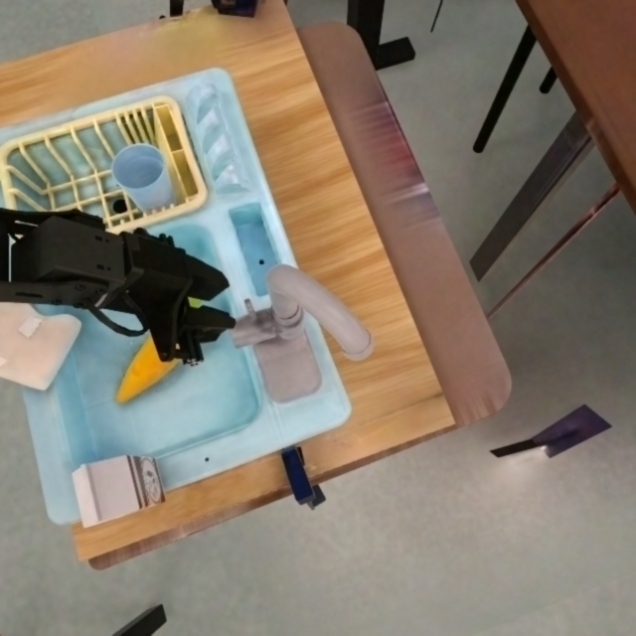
The camera's distance to the yellow dish rack at <188, 188> comes out to 58 centimeters.
The distance separating the gray toy faucet spout at <286, 284> and the surface at <117, 322> is roughly 28 centimeters.
Between the gray toy faucet spout at <286, 284> and the blue clamp at <297, 462>, the more distant from the lens is the blue clamp.
Between the gray toy faucet knob at <248, 329> and the yellow dish rack at <188, 188>, the distance is 21 centimeters.
Out of the blue cup at <132, 170> and the gray toy faucet knob at <248, 329>, closest to the camera is the gray toy faucet knob.
The distance between the lens and the surface at <246, 192> is 54 centimeters.
The front-to-back separation from the surface at <325, 413> back to the surface at <79, 351> is 7 centimeters.
The actual distance between the surface at <193, 442> and the surface at <149, 403> is close to 6 centimeters.
